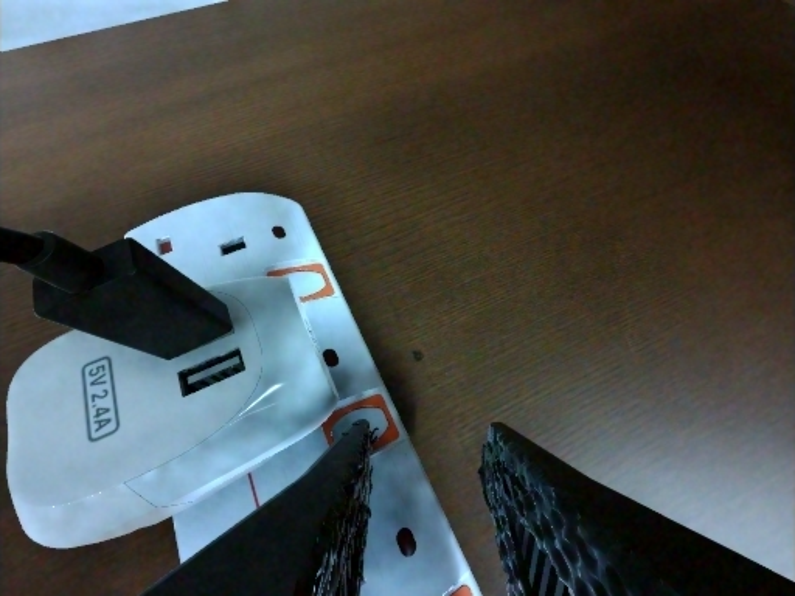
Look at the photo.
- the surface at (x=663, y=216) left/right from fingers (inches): 4.7 to the right
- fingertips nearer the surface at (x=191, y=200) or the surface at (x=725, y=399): surface at (x=725, y=399)
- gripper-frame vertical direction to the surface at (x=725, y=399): down
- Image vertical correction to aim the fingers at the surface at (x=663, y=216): up
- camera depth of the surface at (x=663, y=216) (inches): 6.5
